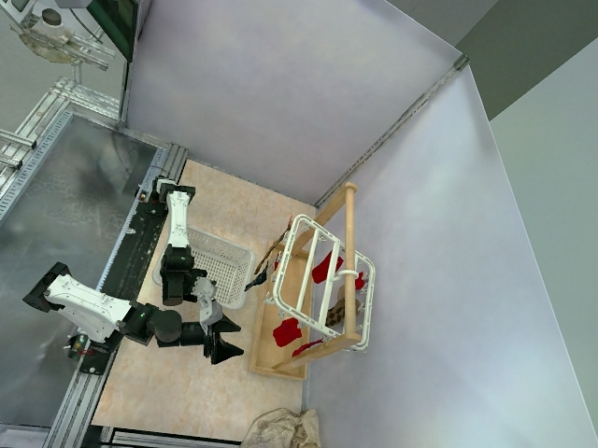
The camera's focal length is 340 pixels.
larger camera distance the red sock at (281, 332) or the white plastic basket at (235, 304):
white plastic basket
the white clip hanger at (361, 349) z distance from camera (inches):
41.7
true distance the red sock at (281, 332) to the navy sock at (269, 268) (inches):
8.9
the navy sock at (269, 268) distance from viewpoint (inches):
42.5
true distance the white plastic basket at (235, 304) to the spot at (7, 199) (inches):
34.8
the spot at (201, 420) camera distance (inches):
45.5
